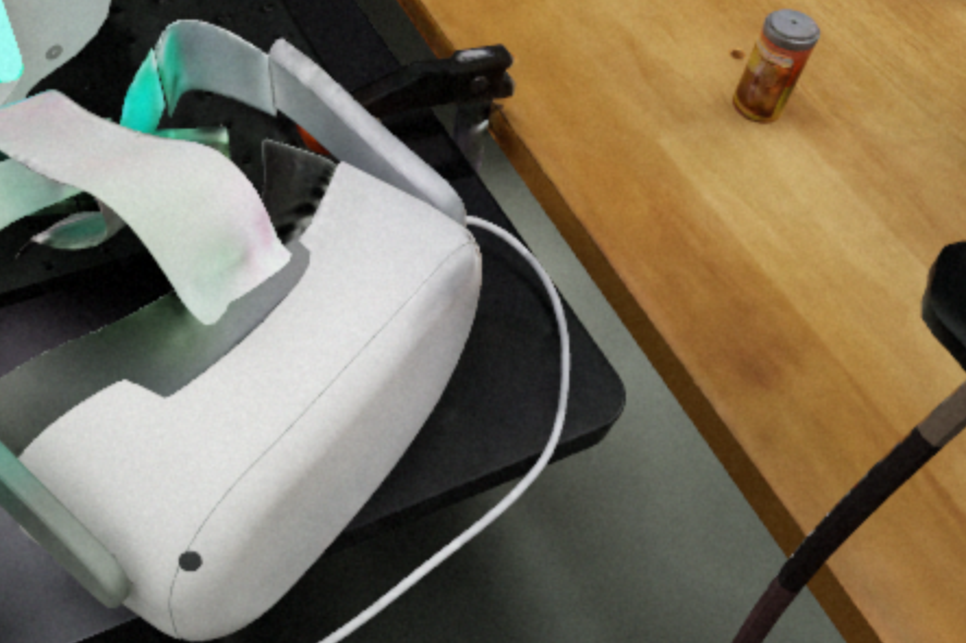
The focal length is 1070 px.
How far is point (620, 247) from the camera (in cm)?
49.7
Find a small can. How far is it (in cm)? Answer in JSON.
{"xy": [777, 38], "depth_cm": 52.6}
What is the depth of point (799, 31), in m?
0.526
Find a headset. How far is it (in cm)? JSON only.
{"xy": [254, 365], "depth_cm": 33.1}
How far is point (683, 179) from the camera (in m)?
0.531
